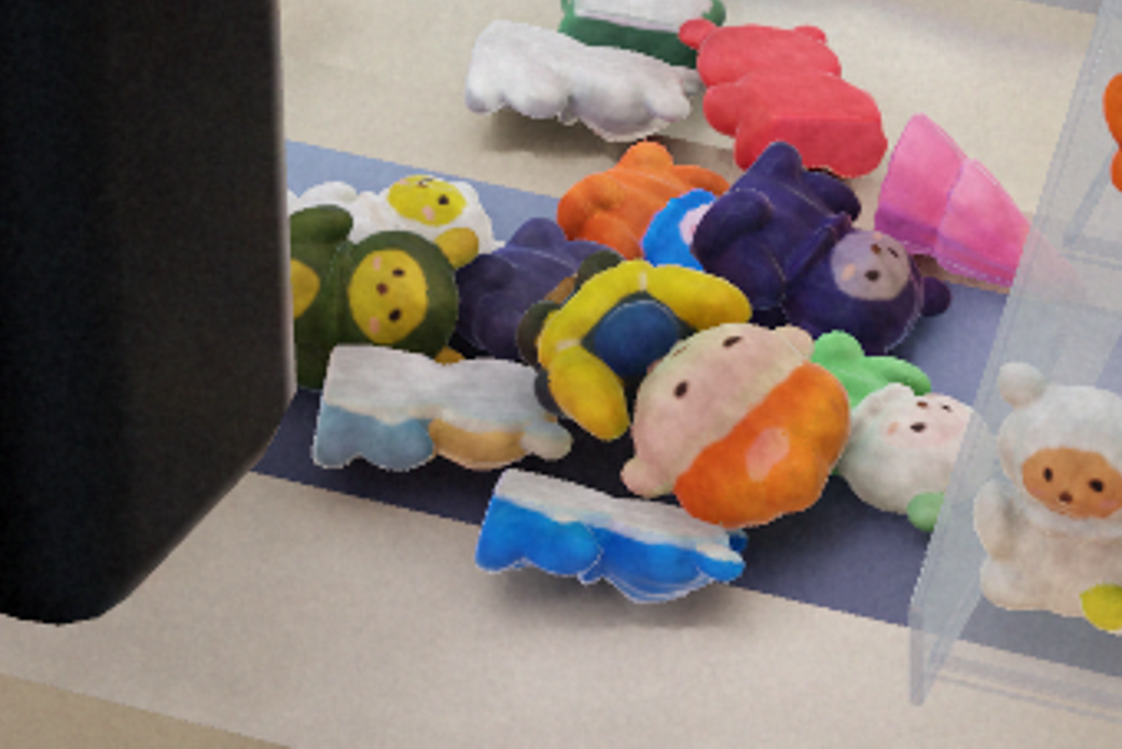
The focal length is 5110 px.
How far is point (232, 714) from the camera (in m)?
1.03
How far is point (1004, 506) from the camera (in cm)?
102.8
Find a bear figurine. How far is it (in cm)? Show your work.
Pixel: (592, 549)
Endpoints: (485, 517), (742, 570)
Apparent size = √((742 − 485)² + (570 − 517)²) = 262 px
Physical size ≈ 5.3 cm
Distance from the camera = focal length × physical size / apparent size = 5110 × 5.3 / 262 = 103.4 cm
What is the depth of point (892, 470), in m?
1.08
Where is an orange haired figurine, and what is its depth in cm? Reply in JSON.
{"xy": [780, 414], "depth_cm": 105.8}
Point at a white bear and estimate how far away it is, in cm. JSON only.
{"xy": [1087, 447], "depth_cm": 100.8}
